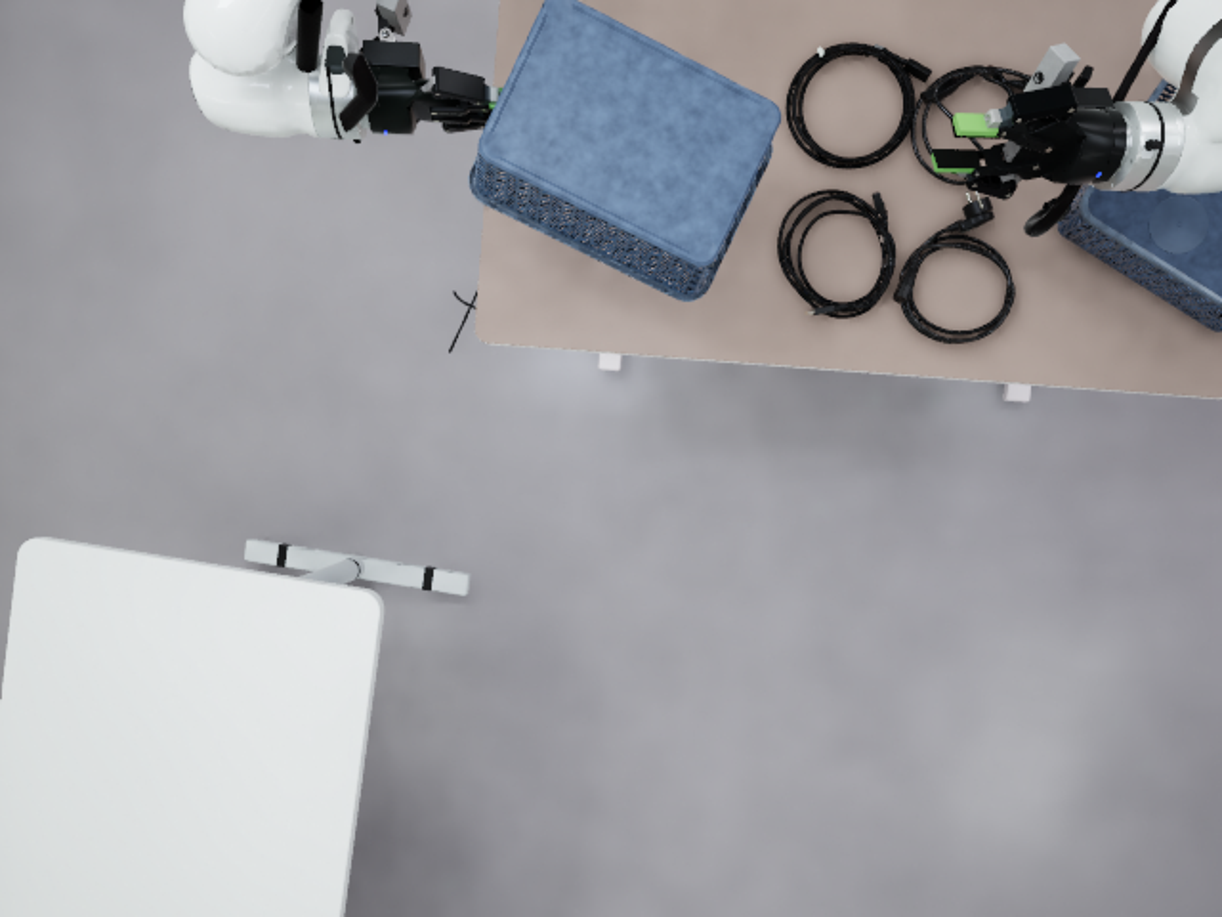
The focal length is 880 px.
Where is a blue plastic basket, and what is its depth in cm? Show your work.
Position in the image: (587, 85)
Opposite edges: (502, 88), (746, 209)
Span in pixels = √((746 - 502)² + (209 - 88)²) = 272 px
Real span ≈ 27.8 cm
Depth = focal length · real span / span in pixels = 880 · 27.8 / 272 = 89.9 cm
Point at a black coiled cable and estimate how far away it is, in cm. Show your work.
Position in the image: (890, 253)
Opposite edges: (836, 189), (836, 319)
Span in pixels = 319 - 189 = 130 px
Real span ≈ 18.1 cm
Depth = focal length · real span / span in pixels = 880 · 18.1 / 130 = 122.5 cm
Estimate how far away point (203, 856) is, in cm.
149.0
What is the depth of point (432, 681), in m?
2.25
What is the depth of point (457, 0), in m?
2.19
